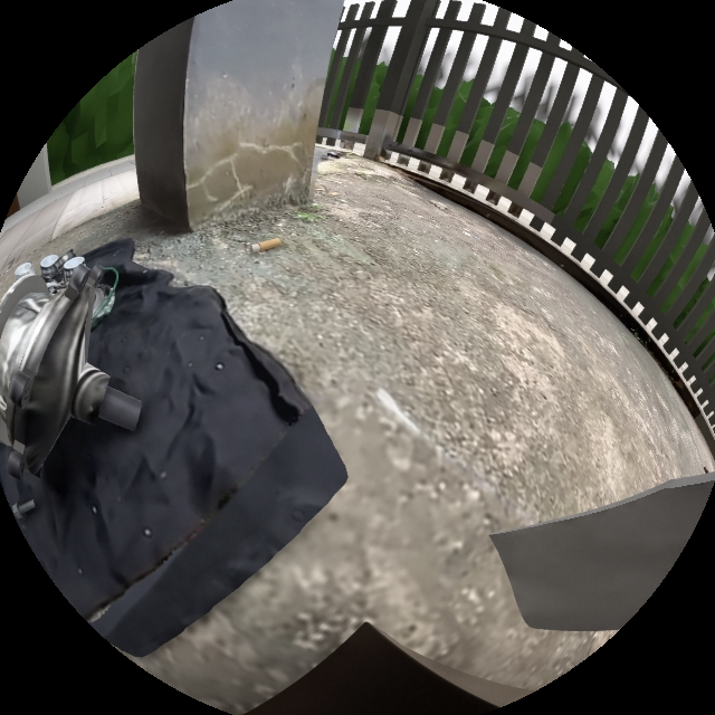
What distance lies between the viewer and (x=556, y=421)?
0.244m

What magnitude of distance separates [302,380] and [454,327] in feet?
0.659

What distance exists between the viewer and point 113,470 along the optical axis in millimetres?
113

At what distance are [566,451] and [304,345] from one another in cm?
31.2

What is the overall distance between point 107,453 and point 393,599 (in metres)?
0.221

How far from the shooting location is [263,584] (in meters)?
0.105

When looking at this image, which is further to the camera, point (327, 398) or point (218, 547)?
point (327, 398)

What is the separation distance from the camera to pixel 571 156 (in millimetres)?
606

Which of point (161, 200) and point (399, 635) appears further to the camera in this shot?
point (161, 200)

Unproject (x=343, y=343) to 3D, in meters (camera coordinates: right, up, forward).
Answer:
(-0.013, 0.013, 0.247)

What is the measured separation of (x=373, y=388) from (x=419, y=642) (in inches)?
8.08

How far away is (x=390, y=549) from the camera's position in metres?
0.136

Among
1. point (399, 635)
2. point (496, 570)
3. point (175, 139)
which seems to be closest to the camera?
point (399, 635)

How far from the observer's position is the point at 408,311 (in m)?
0.308

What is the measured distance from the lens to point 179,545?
0.332 ft

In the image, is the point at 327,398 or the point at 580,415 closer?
the point at 327,398

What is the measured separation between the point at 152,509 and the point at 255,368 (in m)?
0.135

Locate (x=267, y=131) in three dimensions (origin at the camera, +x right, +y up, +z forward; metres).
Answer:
(-0.154, 0.389, 0.310)

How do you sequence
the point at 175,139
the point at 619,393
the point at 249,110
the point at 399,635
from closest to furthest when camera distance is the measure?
the point at 399,635 < the point at 175,139 < the point at 249,110 < the point at 619,393

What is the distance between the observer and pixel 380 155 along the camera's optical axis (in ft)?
3.672

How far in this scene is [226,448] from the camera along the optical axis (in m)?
0.152

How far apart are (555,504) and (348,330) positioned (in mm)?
278

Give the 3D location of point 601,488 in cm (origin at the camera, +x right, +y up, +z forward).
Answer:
(29.8, -16.0, 18.8)
